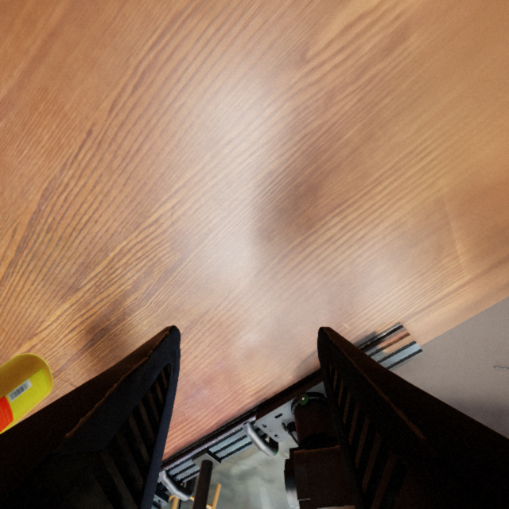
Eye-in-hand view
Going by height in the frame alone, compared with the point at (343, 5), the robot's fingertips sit lower.
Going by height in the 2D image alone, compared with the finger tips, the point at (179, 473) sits lower.
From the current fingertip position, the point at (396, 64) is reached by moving 157 mm to the right, 174 mm up and 232 mm forward.
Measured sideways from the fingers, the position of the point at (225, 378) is 54 mm to the left.
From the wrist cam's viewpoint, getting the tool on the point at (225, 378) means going down.
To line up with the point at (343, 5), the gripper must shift right.
